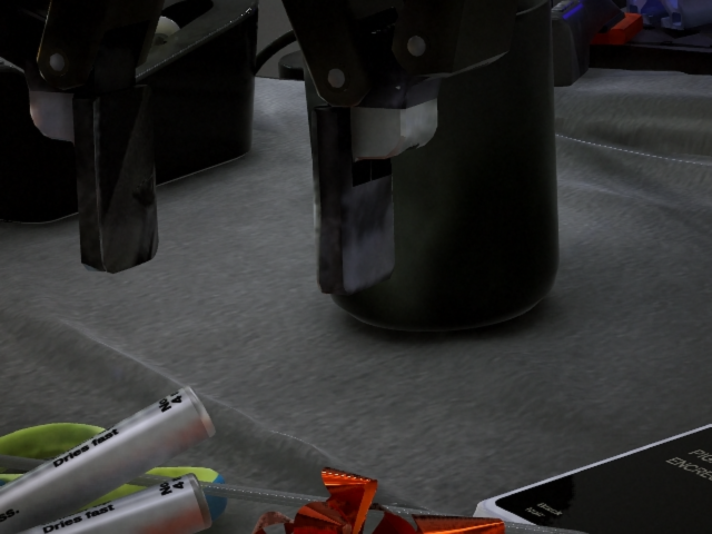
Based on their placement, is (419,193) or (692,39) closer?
(419,193)

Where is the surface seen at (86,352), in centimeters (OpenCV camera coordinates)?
(-8.8, 2.8, 79.1)

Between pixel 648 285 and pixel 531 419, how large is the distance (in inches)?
5.06

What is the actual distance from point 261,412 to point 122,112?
0.782 ft

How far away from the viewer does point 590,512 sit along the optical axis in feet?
1.980

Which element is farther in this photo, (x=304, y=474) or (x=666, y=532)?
(x=304, y=474)

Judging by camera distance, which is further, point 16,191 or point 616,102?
point 616,102

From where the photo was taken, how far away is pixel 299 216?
943 millimetres

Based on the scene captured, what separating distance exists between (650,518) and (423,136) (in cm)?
15.4

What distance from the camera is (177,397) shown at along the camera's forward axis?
539 mm

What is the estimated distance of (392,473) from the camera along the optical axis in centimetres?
68.8

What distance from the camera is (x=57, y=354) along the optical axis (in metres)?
0.798

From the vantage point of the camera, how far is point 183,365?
78.7cm

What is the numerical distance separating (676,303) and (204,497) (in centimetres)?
32.2

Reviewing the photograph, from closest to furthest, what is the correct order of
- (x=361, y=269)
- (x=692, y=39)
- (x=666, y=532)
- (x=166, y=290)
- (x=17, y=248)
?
(x=361, y=269) → (x=666, y=532) → (x=166, y=290) → (x=17, y=248) → (x=692, y=39)

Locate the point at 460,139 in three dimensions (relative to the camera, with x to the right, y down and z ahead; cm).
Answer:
(3.3, -4.0, 76.3)

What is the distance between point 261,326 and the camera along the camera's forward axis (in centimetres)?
81.8

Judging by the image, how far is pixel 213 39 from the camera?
100.1cm

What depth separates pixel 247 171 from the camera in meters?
1.009

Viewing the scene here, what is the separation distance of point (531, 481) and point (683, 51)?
1.536ft

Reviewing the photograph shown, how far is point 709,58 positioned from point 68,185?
1.029ft

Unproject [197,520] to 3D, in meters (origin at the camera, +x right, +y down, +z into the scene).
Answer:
(-0.034, 0.055, 0.524)

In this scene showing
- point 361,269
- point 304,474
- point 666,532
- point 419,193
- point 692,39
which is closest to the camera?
point 361,269
